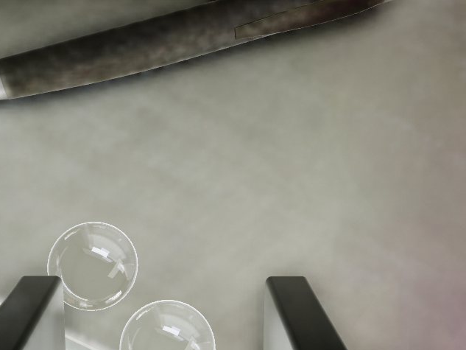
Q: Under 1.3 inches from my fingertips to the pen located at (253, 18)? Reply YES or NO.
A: NO
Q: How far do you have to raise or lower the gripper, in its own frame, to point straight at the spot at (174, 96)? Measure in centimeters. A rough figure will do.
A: Go 4 centimeters up.
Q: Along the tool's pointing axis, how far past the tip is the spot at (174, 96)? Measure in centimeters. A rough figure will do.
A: 5 centimeters along the approach axis.
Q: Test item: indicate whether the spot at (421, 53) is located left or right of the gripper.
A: Right.
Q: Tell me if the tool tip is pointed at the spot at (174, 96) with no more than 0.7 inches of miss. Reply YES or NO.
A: NO
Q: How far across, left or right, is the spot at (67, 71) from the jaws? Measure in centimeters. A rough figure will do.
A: It's 2 centimeters to the left.
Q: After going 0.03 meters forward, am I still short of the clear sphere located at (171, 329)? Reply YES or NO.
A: NO
